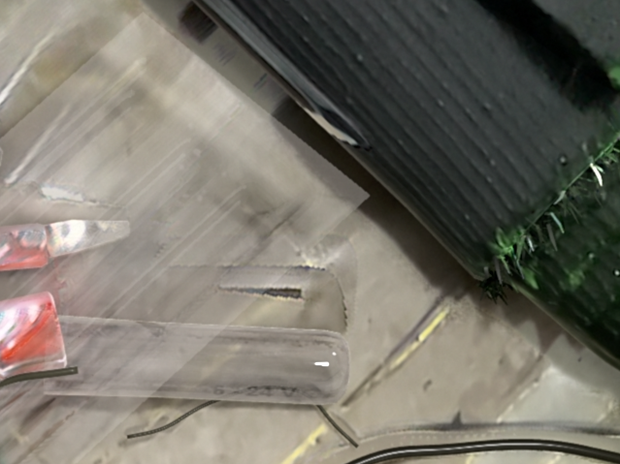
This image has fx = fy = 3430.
the clear plastic packaging at [81, 204] depth	105.5 centimetres
the artificial grass roll at [510, 131] depth estimate	102.7 centimetres
range to the surface at [506, 385]	108.6 centimetres
lens-to-surface at [447, 46] distance	103.0 centimetres
the surface at [351, 258] depth (from camera)	109.2 centimetres
